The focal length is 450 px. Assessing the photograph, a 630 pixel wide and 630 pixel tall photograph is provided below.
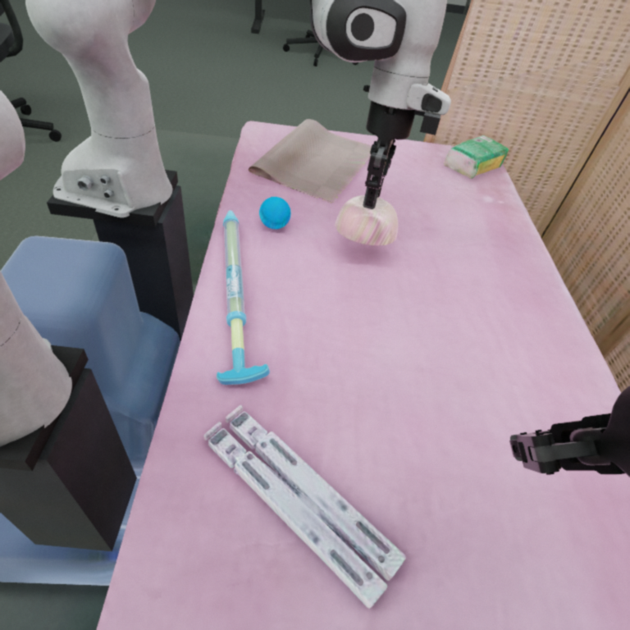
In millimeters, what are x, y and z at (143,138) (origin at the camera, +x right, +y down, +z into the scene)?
(-310, -319, 816)

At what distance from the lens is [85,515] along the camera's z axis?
2.300ft

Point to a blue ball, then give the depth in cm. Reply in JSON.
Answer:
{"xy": [270, 216], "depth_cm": 88.5}

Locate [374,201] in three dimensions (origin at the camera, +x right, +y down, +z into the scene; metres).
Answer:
(0.105, -0.201, 0.801)

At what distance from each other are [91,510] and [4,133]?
57.8cm

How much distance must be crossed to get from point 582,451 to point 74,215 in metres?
0.916

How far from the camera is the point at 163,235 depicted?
92.6cm

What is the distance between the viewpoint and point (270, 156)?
1.087 m

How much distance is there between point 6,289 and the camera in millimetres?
477

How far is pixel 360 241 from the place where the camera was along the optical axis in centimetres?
82.1

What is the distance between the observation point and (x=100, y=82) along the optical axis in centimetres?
71.6

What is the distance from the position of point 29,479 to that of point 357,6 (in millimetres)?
773

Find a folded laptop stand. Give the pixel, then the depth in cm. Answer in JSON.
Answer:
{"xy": [313, 513], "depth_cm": 53.3}

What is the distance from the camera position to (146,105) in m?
0.791

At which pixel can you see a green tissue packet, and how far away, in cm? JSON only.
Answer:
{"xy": [464, 162], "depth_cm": 115.2}

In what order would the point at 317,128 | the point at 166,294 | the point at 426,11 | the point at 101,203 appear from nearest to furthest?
the point at 426,11 → the point at 101,203 → the point at 166,294 → the point at 317,128

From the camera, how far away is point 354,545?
516 mm

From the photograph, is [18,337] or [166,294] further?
[166,294]

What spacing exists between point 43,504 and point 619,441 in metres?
0.744
